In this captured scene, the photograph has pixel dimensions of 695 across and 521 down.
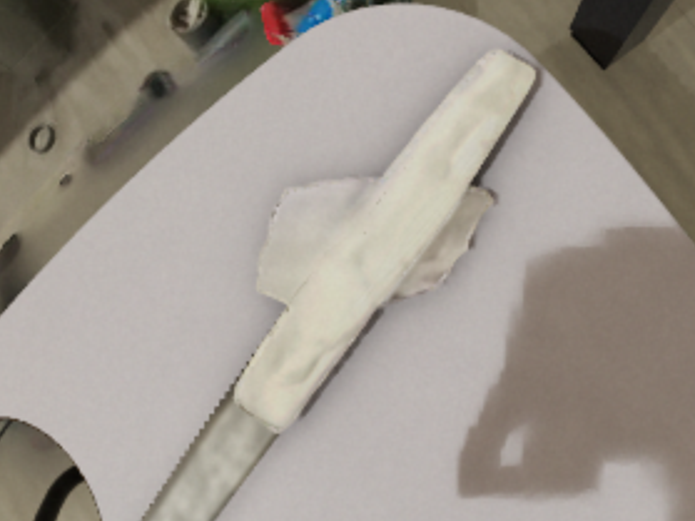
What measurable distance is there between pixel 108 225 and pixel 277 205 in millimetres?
61

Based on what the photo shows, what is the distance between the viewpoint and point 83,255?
0.673 feet

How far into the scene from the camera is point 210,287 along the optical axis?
0.197m

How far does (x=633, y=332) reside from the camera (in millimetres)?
176

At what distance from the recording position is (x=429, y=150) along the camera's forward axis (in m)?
0.180

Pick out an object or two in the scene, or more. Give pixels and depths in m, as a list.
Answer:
- saw blade (342, 233): 0.183 m

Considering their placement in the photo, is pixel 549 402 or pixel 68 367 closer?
pixel 549 402

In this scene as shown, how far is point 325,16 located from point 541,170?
0.295 meters

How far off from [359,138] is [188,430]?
0.107m

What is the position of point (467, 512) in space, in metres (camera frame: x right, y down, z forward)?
(0.035, 0.077, 0.179)

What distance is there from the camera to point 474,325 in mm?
184

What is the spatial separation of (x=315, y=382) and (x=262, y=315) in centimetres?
2.8

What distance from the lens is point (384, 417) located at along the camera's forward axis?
0.185 metres

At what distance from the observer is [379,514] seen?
0.183 m

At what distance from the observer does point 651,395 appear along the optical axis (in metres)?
0.174

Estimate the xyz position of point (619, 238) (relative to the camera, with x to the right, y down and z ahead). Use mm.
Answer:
(82, -8, 180)
